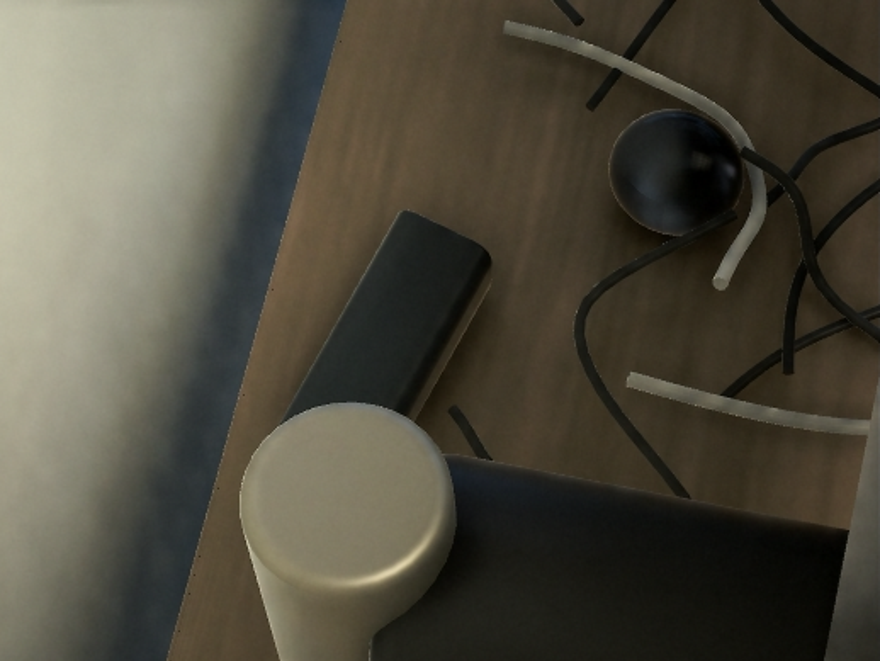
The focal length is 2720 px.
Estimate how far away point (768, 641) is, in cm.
59.2
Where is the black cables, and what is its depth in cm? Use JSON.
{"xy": [629, 271], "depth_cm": 98.4}
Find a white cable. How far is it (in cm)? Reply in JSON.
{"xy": [716, 401], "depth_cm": 93.5}
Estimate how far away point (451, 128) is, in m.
1.045
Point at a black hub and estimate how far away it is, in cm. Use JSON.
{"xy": [428, 293], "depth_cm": 97.4}
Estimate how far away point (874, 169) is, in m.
1.021
